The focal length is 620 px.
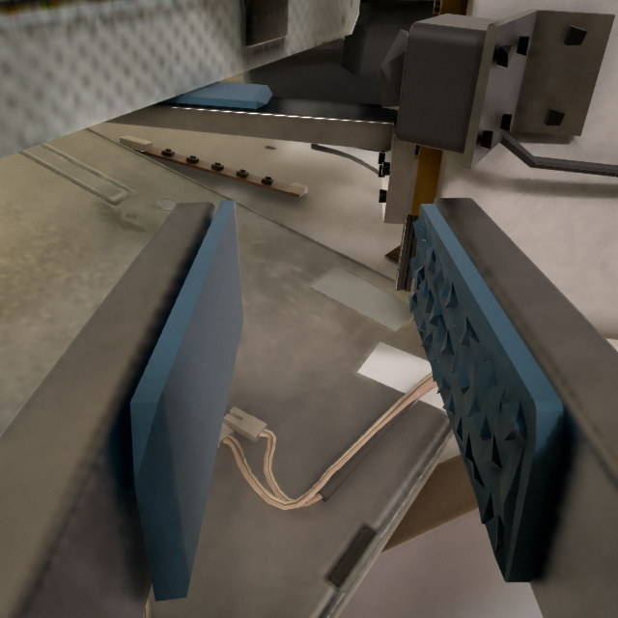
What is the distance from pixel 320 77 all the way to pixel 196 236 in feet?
1.33

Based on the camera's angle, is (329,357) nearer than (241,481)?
No

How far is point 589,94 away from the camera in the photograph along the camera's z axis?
147mm

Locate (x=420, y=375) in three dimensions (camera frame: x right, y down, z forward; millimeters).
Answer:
(42, 25, 234)

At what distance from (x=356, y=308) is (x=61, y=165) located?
0.17 metres

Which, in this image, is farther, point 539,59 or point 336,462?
point 336,462

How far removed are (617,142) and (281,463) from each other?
0.13 meters

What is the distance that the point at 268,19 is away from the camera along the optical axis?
20.0 cm

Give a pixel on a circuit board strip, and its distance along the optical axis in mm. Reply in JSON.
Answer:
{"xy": [133, 143], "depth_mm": 349}

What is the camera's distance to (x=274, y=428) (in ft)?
0.67

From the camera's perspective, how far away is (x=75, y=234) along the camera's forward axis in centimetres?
27.2

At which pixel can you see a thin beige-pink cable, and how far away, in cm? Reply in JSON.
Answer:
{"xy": [332, 469], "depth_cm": 18.7}

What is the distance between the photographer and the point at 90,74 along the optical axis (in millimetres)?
138

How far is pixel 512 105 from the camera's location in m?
0.14

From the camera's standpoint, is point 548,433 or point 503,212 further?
point 503,212

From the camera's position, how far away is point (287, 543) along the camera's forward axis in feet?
0.57

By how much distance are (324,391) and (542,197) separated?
0.325 feet

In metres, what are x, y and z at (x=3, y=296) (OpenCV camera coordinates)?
(-0.116, -0.005, 0.235)

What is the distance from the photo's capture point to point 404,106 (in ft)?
0.42
